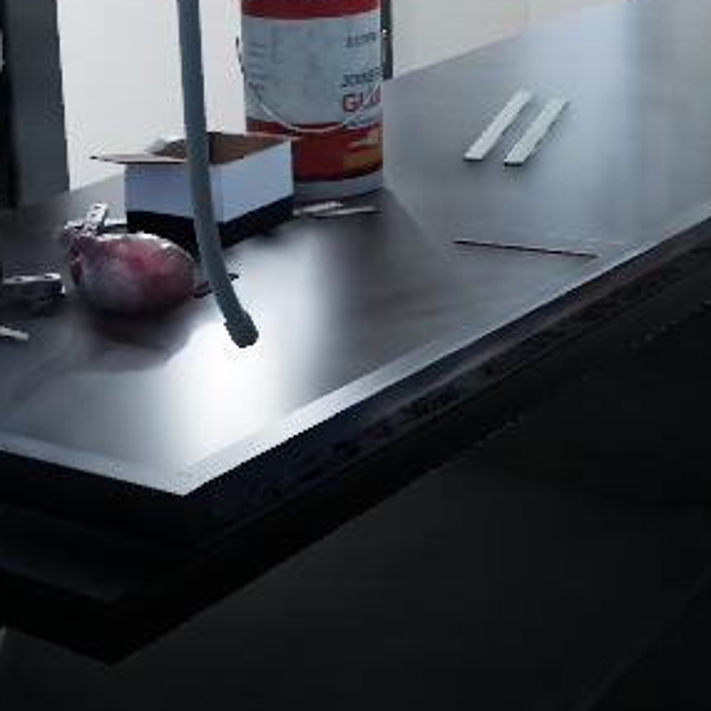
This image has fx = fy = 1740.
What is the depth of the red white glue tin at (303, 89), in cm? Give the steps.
Real size ~ 14.1 cm
Edges: (244, 92), (382, 86)
Apparent size = sqrt((382 - 244)**2 + (92 - 86)**2) = 138 px
Distance = focal length * real size / apparent size = 1740 * 14.1 / 138 = 177.8 cm
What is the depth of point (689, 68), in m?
2.33
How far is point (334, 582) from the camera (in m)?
1.82
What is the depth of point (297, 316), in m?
1.43
